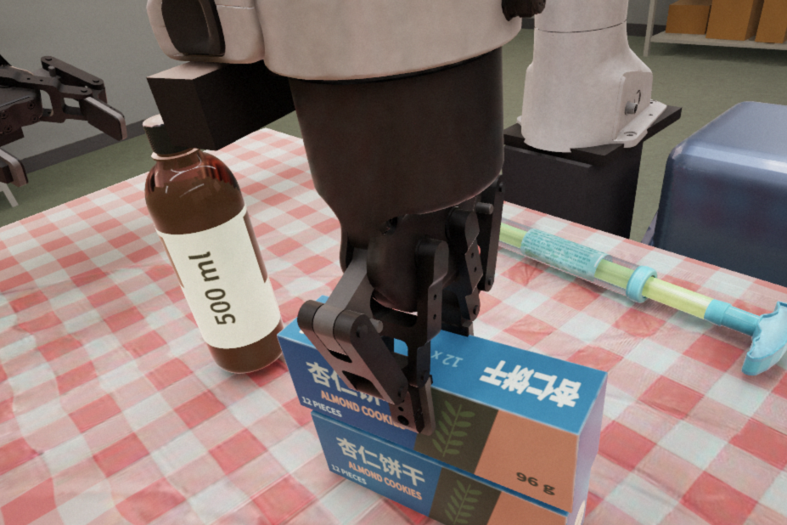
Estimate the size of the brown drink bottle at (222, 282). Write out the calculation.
Actual span ≈ 17.7 cm
Edges: (177, 152), (254, 371)
Apparent span = √((254 - 177)² + (371 - 152)²) = 232 px
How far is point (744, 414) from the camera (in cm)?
37.9
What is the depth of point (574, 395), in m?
0.25
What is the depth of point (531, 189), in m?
0.80
